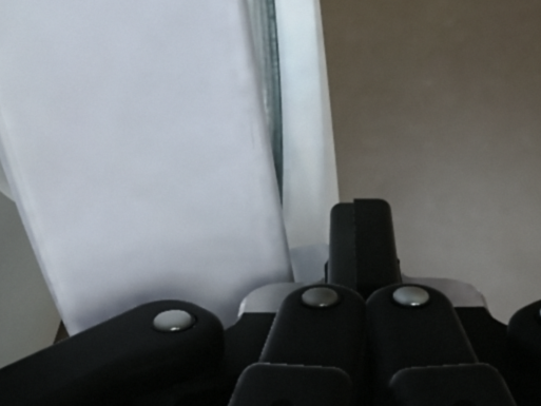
Report the depth difference of the surface at [417, 203] with respect to the surface at [154, 168]. Answer in a sentence.
The front-to-back separation from the surface at [154, 168] back to the surface at [417, 203] is 748 millimeters.
Depth estimate for the surface at [475, 76], please. Tell me briefly.
The camera depth at the surface at [475, 76] is 886 millimeters.
I'd like to know the distance between the surface at [335, 343] and the surface at [55, 300]. Answer in a sentence.
The straight-line distance between the surface at [335, 343] and the surface at [55, 300] is 73 millimeters.
Say which is nearer to the lens: the surface at [335, 343] or the surface at [81, 302]. Answer in a sentence.
Looking at the surface at [335, 343] and the surface at [81, 302], the camera sits closer to the surface at [335, 343].
Measure the straight-line distance from the surface at [417, 203] to the surface at [81, 302]. Answer in a sentence.
The 3D distance between the surface at [417, 203] and the surface at [81, 302] comes to 757 millimeters.
Could you work out the distance between the surface at [475, 76] and the surface at [334, 26]? Answer in a sentence.
The actual distance between the surface at [475, 76] and the surface at [334, 26] is close to 154 millimeters.
Which is more close to camera, the surface at [334, 26] or the surface at [55, 300]? Answer in a sentence.
Comparing how far the surface at [334, 26] and the surface at [55, 300] are from the camera, the nearer is the surface at [55, 300].
